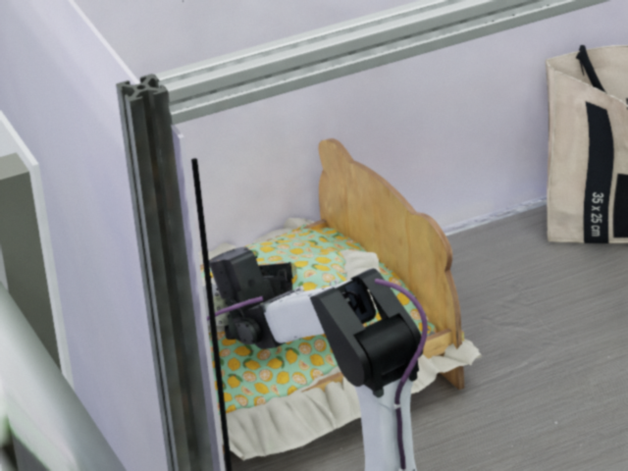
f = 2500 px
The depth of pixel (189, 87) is 2.42 m.
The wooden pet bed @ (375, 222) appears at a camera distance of 3.69 m.
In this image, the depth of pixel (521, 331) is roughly 3.75 m.
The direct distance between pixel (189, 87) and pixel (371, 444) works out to 0.84 m.
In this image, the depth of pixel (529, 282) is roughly 3.85 m.
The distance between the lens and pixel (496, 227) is 3.99 m.
